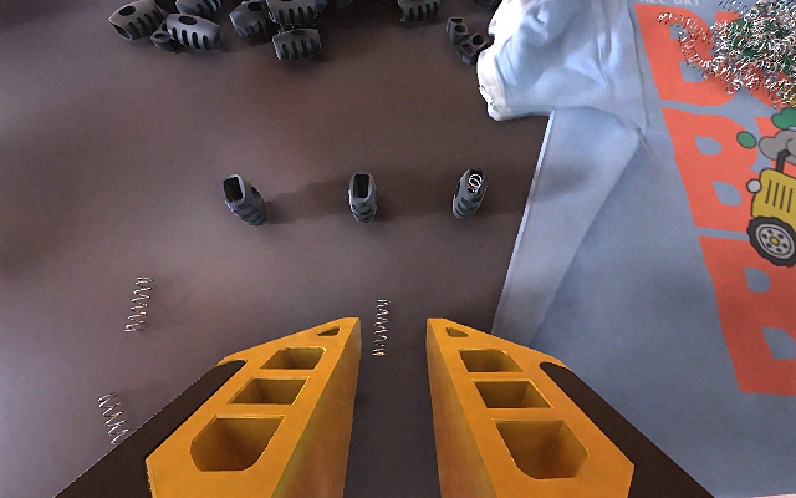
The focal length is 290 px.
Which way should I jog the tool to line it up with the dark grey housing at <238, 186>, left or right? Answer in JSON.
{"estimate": "left"}
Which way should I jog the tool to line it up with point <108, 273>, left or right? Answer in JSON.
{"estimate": "left"}
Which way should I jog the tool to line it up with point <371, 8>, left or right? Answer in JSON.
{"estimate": "left"}
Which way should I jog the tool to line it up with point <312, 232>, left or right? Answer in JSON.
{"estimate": "left"}
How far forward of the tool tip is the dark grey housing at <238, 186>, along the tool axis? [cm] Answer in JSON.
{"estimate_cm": 3.4}
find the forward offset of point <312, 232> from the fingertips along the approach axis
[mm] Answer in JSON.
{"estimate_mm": 37}
